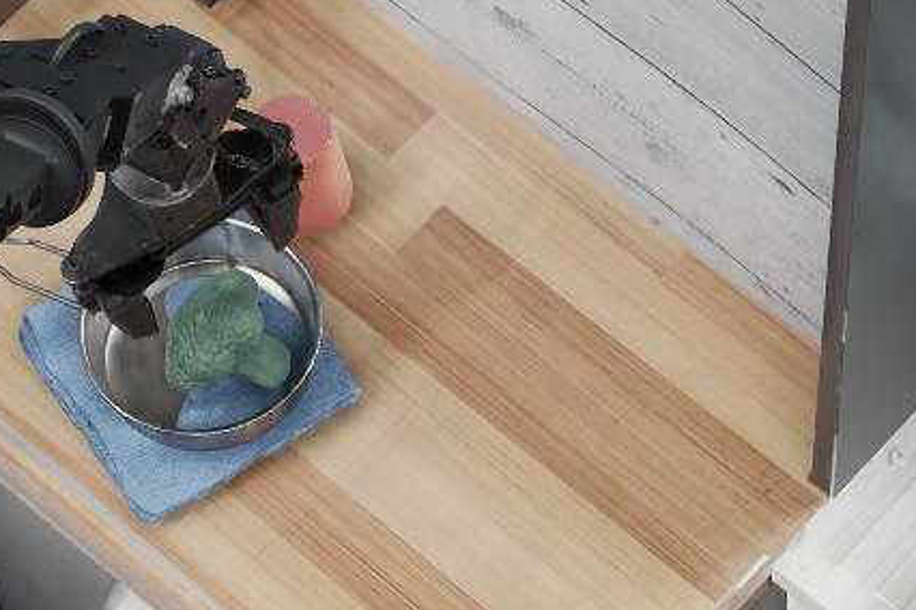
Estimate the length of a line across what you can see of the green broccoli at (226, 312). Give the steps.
Actual span: about 4.1 cm
Opposite edges: (225, 270), (228, 375)
Apparent span = sqrt((228 - 225)^2 + (375 - 270)^2) = 105 px
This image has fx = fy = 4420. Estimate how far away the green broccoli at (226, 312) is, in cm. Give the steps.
Depth = focal length * actual span / apparent span = 4420 * 4.1 / 105 = 172.6 cm
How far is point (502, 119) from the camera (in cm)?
181.5
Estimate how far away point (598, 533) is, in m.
1.73
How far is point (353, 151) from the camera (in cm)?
181.2
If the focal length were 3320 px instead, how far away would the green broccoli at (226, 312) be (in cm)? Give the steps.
Depth = focal length * actual span / apparent span = 3320 * 4.1 / 105 = 129.6 cm
